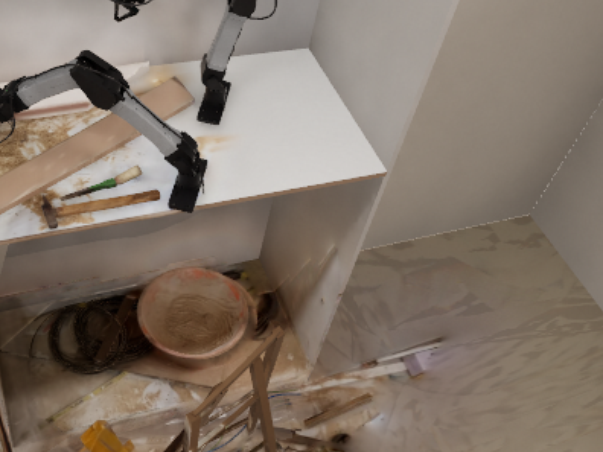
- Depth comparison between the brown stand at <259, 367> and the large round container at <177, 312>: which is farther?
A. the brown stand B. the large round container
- B
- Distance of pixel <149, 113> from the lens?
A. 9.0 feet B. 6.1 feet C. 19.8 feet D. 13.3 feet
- B
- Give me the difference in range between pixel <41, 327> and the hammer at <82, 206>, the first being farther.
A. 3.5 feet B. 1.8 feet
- A
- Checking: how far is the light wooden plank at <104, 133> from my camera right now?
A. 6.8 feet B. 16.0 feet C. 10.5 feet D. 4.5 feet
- A
